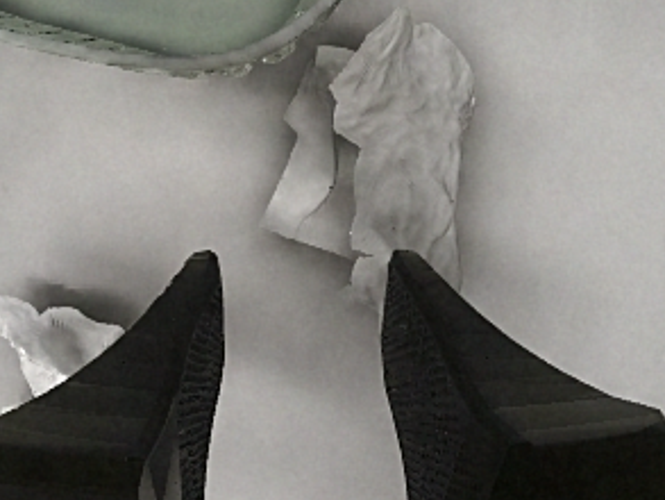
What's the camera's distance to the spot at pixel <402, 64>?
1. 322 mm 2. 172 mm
2
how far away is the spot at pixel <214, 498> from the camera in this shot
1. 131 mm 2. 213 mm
2
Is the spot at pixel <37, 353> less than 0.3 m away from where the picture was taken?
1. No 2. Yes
2
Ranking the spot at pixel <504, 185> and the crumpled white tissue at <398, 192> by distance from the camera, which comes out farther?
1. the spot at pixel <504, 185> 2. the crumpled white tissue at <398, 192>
1
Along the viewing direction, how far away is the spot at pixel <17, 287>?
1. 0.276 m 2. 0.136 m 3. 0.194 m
3
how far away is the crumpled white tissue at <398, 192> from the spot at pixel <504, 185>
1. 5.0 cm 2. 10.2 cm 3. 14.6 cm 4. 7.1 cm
1
